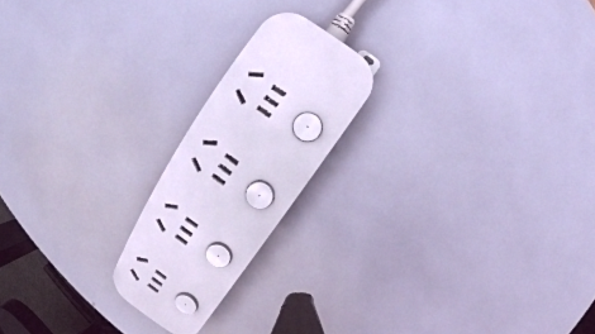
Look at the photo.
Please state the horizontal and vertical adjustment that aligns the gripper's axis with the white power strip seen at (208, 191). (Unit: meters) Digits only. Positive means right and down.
[-0.048, -0.004]
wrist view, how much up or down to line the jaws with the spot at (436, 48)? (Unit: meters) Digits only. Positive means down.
-0.076
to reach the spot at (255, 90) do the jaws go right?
no
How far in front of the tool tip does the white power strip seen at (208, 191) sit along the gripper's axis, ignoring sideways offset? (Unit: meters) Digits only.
0.067
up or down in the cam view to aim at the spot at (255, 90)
up
